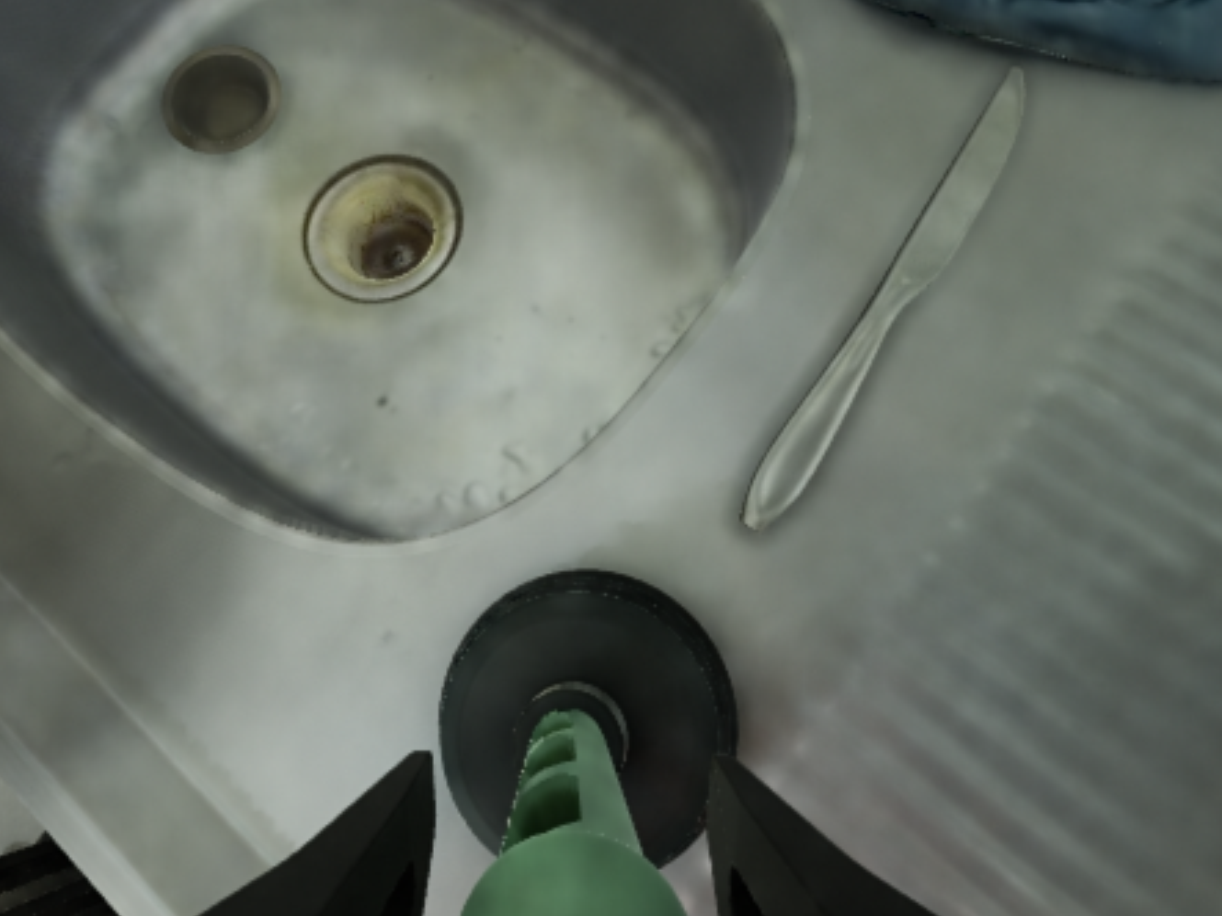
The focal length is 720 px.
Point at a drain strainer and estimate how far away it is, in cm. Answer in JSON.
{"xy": [233, 78], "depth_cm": 42.6}
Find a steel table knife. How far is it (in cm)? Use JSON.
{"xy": [820, 420], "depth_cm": 24.1}
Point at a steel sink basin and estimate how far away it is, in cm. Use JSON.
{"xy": [277, 326], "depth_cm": 39.4}
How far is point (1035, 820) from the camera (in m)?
0.21
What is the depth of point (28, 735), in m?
0.23
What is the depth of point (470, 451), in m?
0.36
